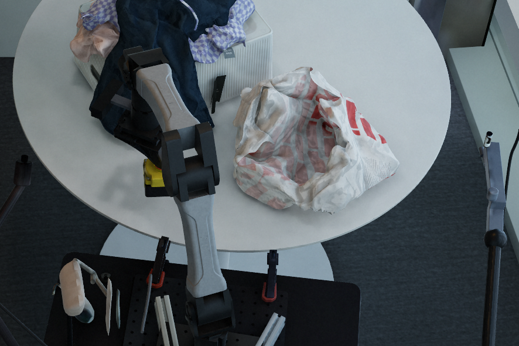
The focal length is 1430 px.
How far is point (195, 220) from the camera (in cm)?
258.5
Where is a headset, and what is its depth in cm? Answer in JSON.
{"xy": [77, 303], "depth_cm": 255.0}
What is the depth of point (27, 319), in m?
3.762
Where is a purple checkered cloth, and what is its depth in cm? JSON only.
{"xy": [203, 46], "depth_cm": 306.0}
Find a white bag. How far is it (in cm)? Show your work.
Location: (351, 158)
Opposite edges: (257, 83), (343, 208)
Size in the image = sqrt((343 - 257)^2 + (208 - 83)^2) = 152 px
Physical size: about 32.4 cm
Depth = focal length * physical size / size in the image = 1430 * 32.4 / 152 = 304.8 cm
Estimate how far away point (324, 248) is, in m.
3.979
